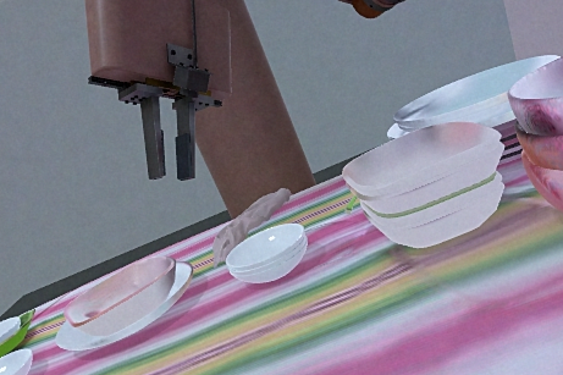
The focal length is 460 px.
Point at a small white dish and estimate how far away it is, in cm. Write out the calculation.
Pixel: (263, 244)
Edge pixels: (228, 265), (303, 228)
Size in pixels = √((303 − 228)² + (265 − 228)²) = 84 px
Physical size ≈ 7.7 cm
Depth = focal length × physical size / size in pixels = 460 × 7.7 / 84 = 42.2 cm
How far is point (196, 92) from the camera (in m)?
0.41
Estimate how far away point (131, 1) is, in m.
0.39
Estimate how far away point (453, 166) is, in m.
0.30
